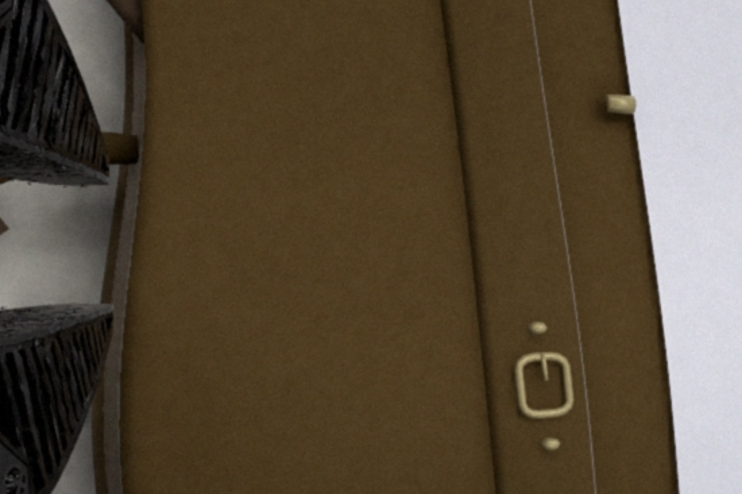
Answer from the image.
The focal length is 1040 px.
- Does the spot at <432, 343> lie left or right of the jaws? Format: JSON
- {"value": "right"}
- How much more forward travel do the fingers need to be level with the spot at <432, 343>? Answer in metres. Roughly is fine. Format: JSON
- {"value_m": 0.08}
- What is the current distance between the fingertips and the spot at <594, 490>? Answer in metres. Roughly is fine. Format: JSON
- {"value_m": 0.16}
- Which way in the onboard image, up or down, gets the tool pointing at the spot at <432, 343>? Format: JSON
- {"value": "down"}
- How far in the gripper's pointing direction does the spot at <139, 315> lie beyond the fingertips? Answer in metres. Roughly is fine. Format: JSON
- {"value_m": 0.03}
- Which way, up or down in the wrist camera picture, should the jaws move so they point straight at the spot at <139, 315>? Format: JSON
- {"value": "down"}
